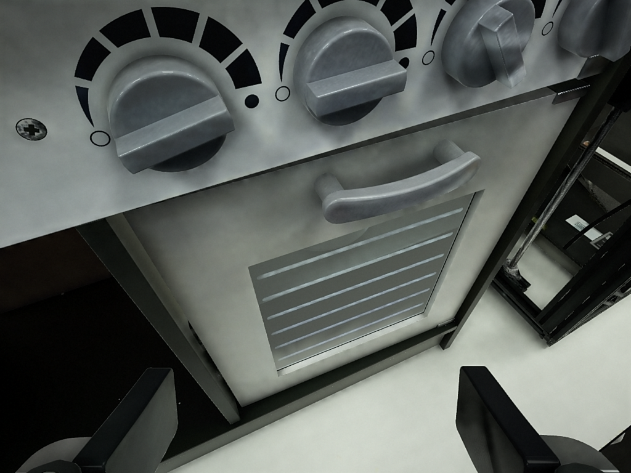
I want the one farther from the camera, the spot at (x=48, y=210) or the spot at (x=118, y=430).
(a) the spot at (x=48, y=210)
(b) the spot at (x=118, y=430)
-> a
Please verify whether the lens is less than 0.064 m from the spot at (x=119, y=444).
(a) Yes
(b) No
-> b
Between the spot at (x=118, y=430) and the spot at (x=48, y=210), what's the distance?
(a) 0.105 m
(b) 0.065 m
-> a
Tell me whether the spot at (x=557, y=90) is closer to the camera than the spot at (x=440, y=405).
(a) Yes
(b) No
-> a
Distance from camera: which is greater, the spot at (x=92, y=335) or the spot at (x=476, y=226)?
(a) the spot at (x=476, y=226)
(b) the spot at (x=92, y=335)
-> b
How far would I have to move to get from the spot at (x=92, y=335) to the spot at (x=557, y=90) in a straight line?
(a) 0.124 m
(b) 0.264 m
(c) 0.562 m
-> c
